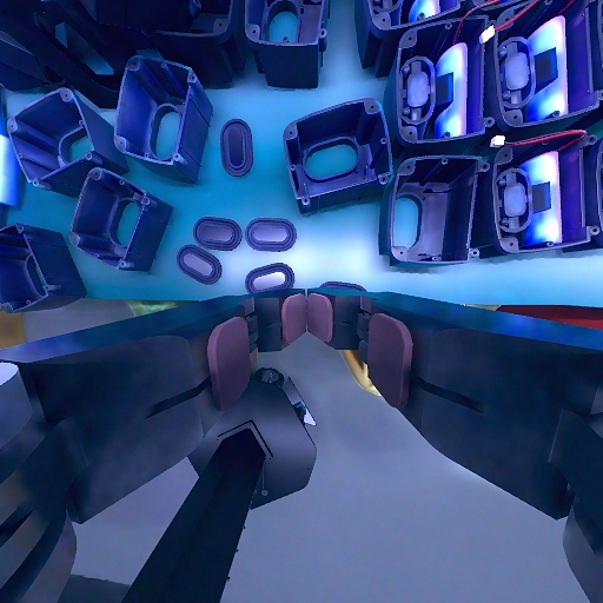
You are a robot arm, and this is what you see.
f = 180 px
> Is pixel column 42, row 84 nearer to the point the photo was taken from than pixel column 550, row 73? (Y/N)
N
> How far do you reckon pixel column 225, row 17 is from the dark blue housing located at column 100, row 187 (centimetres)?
19.0 cm
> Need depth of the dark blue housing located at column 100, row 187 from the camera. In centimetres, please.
16.5 cm
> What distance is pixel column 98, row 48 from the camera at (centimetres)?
13.3 cm
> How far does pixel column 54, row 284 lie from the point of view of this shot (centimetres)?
17.6 cm
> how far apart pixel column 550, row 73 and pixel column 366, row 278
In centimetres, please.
17.9 cm
